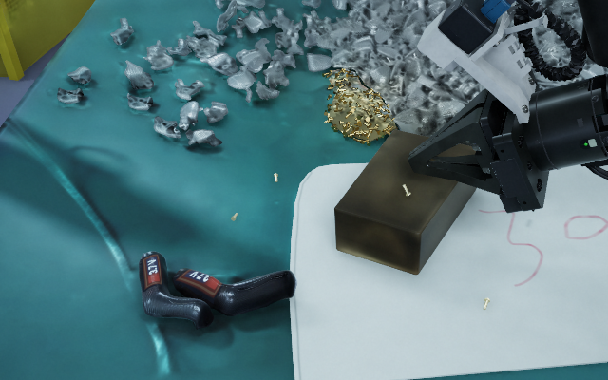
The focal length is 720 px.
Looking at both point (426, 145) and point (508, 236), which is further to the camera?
point (508, 236)

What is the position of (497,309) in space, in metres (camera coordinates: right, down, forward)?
(0.145, 0.089, 0.536)

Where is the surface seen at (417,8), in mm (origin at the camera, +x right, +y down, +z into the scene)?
(146, -233, 919)

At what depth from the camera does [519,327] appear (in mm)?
521

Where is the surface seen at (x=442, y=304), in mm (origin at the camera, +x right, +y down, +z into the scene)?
(105, 87, 543)

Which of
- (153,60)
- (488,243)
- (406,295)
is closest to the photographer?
(406,295)

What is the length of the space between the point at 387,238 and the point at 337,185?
0.119 m

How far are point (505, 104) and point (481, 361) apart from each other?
0.587 feet

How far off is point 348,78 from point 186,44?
0.220m

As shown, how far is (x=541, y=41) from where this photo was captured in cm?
79.6

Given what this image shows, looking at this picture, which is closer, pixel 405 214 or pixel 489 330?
pixel 489 330

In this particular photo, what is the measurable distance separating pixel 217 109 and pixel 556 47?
0.371 meters

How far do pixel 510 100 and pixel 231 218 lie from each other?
26.9 cm

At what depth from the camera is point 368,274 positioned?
57.2 cm

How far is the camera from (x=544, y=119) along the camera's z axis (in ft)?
1.594

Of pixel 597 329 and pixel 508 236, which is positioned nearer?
pixel 597 329

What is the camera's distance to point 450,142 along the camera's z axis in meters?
0.530

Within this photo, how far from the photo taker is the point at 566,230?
1.962 feet

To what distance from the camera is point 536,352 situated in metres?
0.502

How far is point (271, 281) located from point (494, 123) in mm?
199

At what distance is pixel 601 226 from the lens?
0.599 metres

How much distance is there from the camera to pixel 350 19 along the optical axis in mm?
909

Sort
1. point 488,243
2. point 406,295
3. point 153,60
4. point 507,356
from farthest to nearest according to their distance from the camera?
point 153,60 > point 488,243 > point 406,295 > point 507,356
